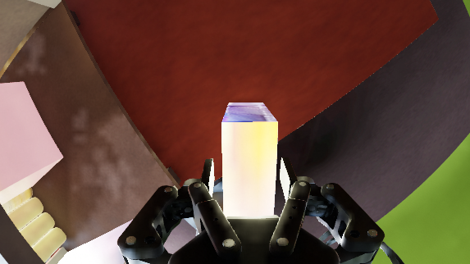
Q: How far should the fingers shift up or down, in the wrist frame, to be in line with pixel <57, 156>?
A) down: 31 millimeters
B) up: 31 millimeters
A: A)
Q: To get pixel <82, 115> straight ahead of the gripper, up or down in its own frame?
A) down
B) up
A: B)
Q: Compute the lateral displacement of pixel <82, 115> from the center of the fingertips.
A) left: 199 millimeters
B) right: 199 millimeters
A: A)
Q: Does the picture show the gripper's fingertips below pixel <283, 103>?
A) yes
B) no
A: A)
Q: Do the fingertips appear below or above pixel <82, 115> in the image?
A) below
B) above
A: A)
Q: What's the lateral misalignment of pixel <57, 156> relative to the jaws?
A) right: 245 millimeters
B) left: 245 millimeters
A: B)
